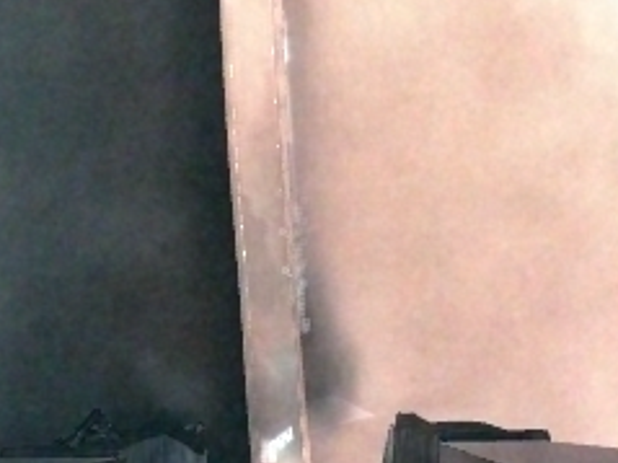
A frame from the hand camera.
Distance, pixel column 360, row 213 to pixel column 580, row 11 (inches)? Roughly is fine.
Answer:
about 2 in
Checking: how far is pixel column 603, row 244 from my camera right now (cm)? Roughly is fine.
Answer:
about 13 cm
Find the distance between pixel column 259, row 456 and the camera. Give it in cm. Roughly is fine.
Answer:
about 9 cm
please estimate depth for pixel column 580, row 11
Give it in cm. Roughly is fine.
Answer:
about 12 cm
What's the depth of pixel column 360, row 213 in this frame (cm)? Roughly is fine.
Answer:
about 10 cm
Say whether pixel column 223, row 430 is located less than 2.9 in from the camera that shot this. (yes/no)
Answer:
no
